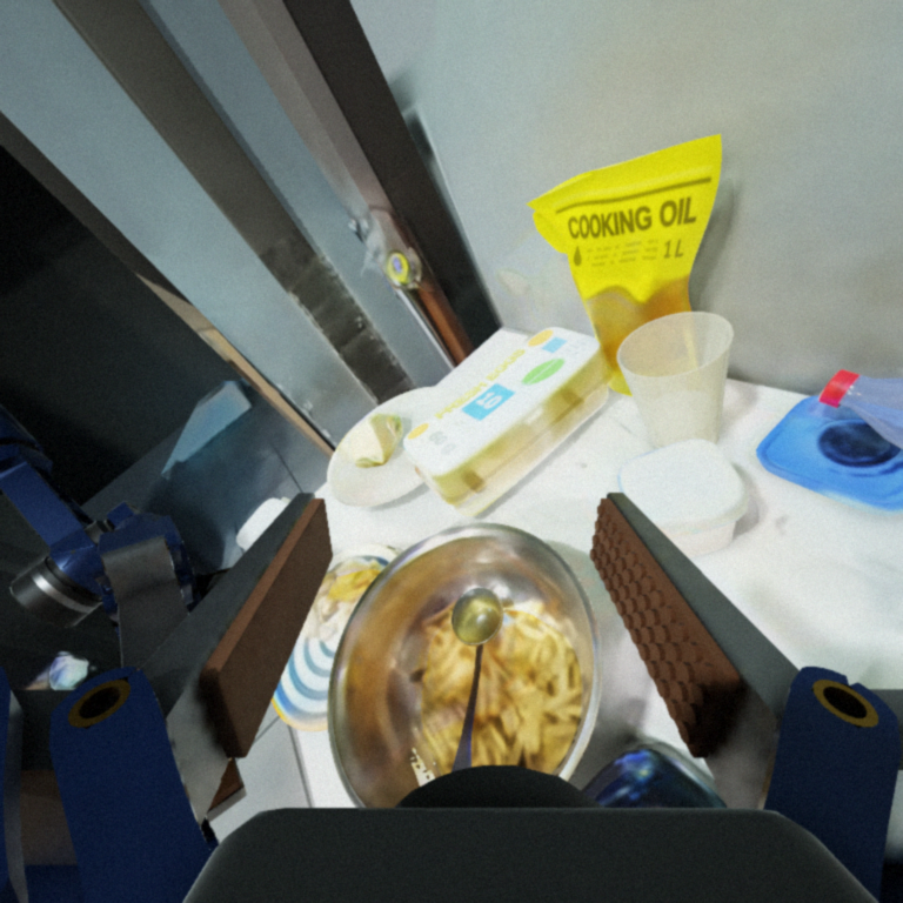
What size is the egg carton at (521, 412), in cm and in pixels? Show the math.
Actual size ≈ 24.8 cm
Endpoints: (427, 485), (603, 350)
Apparent size = sqrt((603 - 427)^2 + (485 - 350)^2) = 222 px
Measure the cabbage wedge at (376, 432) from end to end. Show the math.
Actual size ≈ 8.4 cm
Endpoints: (375, 412), (378, 465)
Apparent size = sqrt((378 - 375)^2 + (465 - 412)^2) = 53 px
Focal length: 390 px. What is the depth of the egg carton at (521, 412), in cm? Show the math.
Depth = focal length * actual size / apparent size = 390 * 24.8 / 222 = 43.6 cm
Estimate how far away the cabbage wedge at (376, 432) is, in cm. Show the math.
Depth = focal length * actual size / apparent size = 390 * 8.4 / 53 = 61.8 cm
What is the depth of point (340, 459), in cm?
67.0
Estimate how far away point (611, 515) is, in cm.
9.9
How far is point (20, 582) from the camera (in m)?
0.337
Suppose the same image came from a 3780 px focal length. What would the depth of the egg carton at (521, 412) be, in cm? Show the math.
Depth = focal length * actual size / apparent size = 3780 * 24.8 / 222 = 422.3 cm
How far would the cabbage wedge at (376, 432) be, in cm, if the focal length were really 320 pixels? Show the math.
Depth = focal length * actual size / apparent size = 320 * 8.4 / 53 = 50.7 cm
